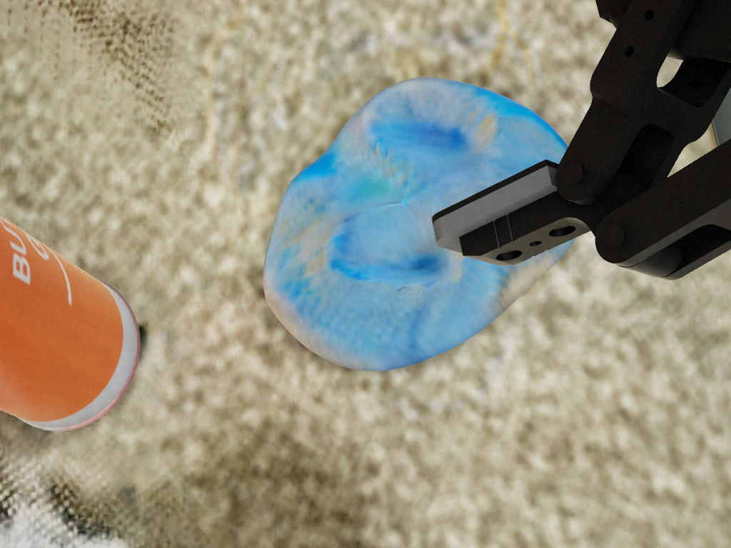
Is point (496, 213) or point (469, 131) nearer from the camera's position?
point (496, 213)

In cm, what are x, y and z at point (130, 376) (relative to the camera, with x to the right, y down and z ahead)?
(-9.4, 4.1, 64.2)

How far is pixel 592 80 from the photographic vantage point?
36.0cm

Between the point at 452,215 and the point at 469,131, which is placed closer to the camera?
the point at 452,215

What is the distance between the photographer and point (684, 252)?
0.365 metres

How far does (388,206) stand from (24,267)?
0.442 ft

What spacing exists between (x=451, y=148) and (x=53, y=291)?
16.3 centimetres

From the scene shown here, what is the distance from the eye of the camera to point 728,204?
34.0 centimetres

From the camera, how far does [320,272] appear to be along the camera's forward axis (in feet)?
1.983

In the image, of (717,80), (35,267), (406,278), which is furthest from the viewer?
(406,278)

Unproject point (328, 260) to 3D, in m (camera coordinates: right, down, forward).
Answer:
(-0.014, -0.005, 0.600)

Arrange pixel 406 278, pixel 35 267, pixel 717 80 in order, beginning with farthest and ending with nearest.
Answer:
pixel 406 278
pixel 35 267
pixel 717 80

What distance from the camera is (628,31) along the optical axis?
0.355 metres

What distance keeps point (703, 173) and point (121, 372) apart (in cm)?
34.4

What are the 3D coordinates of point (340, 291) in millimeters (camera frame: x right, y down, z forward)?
(-9, 7, 599)

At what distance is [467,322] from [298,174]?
0.093m

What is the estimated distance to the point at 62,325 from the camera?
1.914 ft

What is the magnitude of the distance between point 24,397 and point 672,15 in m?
0.331

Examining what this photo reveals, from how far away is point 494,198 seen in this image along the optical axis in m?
0.380

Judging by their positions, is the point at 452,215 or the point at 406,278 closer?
the point at 452,215

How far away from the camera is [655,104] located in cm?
36.0

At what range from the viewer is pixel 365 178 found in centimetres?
62.0
